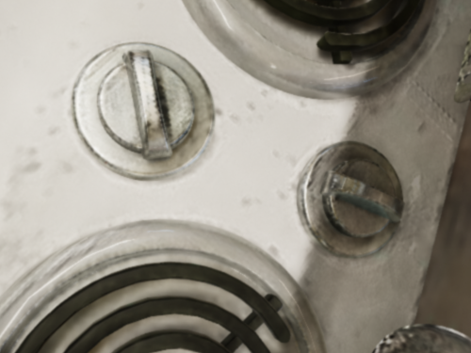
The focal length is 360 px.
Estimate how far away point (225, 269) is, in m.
0.141
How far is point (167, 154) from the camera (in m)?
0.132
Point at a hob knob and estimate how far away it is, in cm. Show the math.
Pixel: (135, 103)
Endpoints: (116, 143), (174, 70)
Apparent size = sqrt((174 - 116)^2 + (143 - 70)^2) = 93 px
Actual size ≈ 3.5 cm
Distance = focal length * actual size / apparent size = 360 * 3.5 / 93 = 13.5 cm
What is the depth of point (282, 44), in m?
0.155
